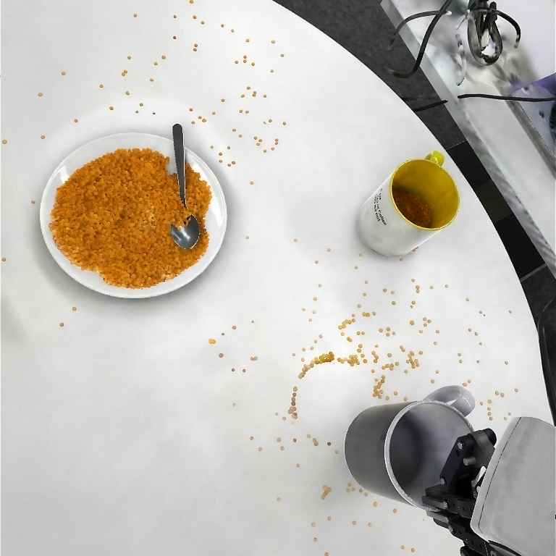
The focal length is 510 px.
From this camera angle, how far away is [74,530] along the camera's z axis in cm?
47.4

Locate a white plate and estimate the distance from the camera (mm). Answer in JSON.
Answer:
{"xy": [213, 218], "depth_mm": 571}

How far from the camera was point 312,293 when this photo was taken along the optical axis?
590 mm

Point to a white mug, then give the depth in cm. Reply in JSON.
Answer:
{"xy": [391, 215], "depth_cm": 54.4}

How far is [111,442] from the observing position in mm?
501

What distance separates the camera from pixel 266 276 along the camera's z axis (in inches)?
22.92

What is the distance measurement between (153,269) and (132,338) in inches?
2.91

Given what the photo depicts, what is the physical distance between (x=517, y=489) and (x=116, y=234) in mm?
435

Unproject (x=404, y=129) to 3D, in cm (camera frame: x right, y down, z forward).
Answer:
(16.7, -19.7, 68.1)

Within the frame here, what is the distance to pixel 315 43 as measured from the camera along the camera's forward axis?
683 millimetres

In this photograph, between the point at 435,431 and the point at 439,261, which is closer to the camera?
the point at 435,431

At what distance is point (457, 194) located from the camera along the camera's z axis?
554 mm

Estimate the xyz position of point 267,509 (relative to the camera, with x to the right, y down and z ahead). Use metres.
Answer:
(-0.011, 0.233, 0.518)

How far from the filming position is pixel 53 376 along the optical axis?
50.4cm

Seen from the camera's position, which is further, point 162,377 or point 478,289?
point 478,289

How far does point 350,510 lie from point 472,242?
35.8 cm

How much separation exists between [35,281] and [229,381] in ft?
0.730

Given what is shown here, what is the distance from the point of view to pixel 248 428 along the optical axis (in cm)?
53.4
